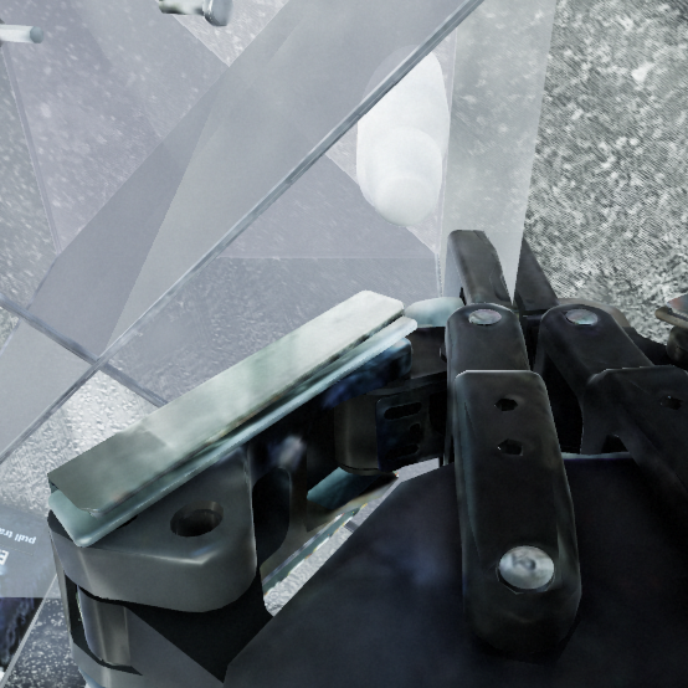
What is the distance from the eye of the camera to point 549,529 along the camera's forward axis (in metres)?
0.081

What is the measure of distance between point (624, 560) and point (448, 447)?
3.0 centimetres

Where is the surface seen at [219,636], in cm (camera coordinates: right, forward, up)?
(-1.3, 8.7, -3.1)

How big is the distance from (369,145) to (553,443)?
166mm

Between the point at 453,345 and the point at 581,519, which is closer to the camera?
the point at 581,519

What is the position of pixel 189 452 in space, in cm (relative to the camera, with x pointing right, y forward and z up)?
(-1.8, 9.3, -1.2)

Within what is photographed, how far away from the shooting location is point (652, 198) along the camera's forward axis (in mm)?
315

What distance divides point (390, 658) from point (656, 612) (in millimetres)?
27

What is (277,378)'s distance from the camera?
105 millimetres

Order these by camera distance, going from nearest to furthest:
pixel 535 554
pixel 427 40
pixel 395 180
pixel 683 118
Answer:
pixel 535 554, pixel 427 40, pixel 395 180, pixel 683 118

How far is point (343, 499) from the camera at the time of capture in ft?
0.422

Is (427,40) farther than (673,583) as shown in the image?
Yes

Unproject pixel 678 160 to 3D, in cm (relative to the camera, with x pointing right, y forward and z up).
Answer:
(12.6, 30.5, 6.9)

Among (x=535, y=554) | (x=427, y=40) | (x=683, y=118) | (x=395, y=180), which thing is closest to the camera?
(x=535, y=554)

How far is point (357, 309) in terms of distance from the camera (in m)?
0.121

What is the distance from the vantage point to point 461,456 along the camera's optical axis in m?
0.093

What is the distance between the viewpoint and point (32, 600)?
0.414 m

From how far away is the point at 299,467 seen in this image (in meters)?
0.112

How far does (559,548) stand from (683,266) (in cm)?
28.5

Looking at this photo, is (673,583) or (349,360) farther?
(349,360)

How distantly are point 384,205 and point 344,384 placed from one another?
117mm

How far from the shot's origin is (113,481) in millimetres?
88

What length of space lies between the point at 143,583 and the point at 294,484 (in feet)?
0.099
